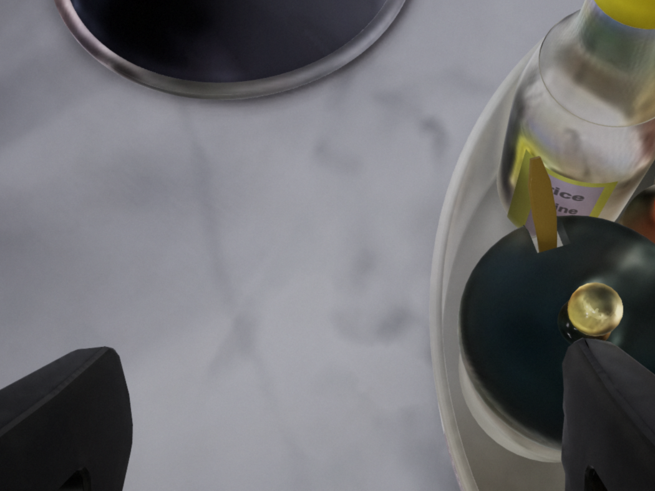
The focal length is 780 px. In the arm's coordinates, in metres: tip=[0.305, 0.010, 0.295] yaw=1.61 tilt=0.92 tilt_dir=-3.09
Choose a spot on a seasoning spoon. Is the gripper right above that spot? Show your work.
Seasoning spoon: pixel (541, 219)
Spot straight below the gripper: below the image
Offset right in the image ≈ 0.050 m
Offset up in the image ≈ 0.076 m
Image right, in the arm's axes = (cos(yaw), sin(yaw)) = (cos(1.61), sin(1.61)) = (-0.039, 0.999)
Image up, in the arm's axes = (-sin(yaw), cos(yaw)) = (-0.999, -0.039)
Move = offset right × image right + offset up × image up = 0.050 × (-0.039, 0.999) + 0.076 × (-0.999, -0.039) = (-0.078, 0.047) m
New position = tip + move = (0.305, 0.010) + (-0.078, 0.047) = (0.227, 0.057) m
Distance to move = √((-0.078)² + 0.047²) = 0.091 m
Lined up (within 0.02 m)? 0.091 ≥ 0.02, so no
